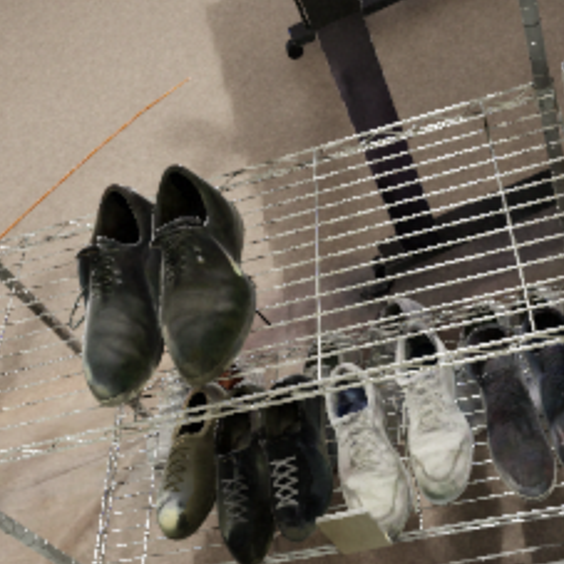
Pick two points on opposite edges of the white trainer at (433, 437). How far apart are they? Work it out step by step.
Physical size ~ 10.6 cm
Edge pixels: (405, 444), (471, 428)
Apparent size = sqrt((471 - 405)**2 + (444 - 428)**2) = 68 px
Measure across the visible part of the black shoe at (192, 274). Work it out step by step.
Physical size ~ 9.7 cm
Edge pixels: (161, 279), (241, 268)
Apparent size = sqrt((241 - 161)**2 + (279 - 268)**2) = 81 px
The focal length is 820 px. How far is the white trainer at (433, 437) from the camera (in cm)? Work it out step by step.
Distance = focal length * physical size / apparent size = 820 * 10.6 / 68 = 127.8 cm
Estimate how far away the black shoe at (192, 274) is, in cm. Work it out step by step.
Distance = focal length * physical size / apparent size = 820 * 9.7 / 81 = 98.2 cm
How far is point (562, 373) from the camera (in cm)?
122.7
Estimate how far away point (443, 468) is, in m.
1.229
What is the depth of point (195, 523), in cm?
136.0
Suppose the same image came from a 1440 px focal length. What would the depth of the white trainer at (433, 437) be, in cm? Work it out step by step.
Distance = focal length * physical size / apparent size = 1440 * 10.6 / 68 = 224.5 cm
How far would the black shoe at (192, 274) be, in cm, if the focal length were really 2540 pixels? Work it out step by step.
Distance = focal length * physical size / apparent size = 2540 * 9.7 / 81 = 304.2 cm
